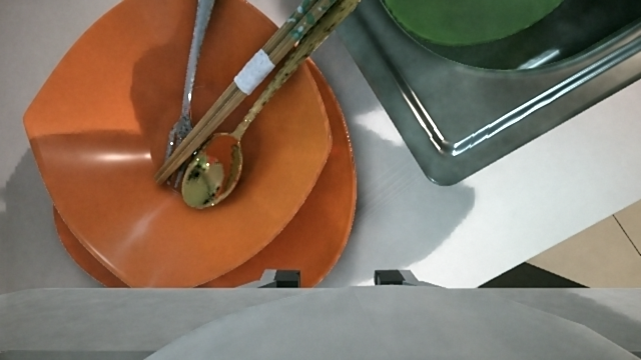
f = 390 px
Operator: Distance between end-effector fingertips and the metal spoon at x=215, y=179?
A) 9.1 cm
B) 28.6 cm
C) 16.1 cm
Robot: C)
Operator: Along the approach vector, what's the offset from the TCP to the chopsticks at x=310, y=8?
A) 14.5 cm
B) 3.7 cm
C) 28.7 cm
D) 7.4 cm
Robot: D)
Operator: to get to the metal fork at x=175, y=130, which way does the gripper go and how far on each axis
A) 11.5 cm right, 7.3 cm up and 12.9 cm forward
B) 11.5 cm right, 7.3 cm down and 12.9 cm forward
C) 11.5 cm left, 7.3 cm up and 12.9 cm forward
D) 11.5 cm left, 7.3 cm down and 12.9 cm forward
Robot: C)
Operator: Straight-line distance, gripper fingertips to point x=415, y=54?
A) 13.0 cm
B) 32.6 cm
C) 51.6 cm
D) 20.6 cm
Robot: D)
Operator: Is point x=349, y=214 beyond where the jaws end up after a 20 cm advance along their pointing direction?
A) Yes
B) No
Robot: B)
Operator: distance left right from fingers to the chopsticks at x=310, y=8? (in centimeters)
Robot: 1.3 cm left.
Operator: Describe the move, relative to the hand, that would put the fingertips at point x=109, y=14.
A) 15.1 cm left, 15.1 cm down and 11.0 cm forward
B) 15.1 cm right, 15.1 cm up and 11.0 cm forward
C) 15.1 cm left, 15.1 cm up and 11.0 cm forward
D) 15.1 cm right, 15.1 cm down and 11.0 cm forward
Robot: C)
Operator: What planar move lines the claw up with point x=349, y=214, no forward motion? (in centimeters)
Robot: 1.3 cm right and 1.3 cm up.
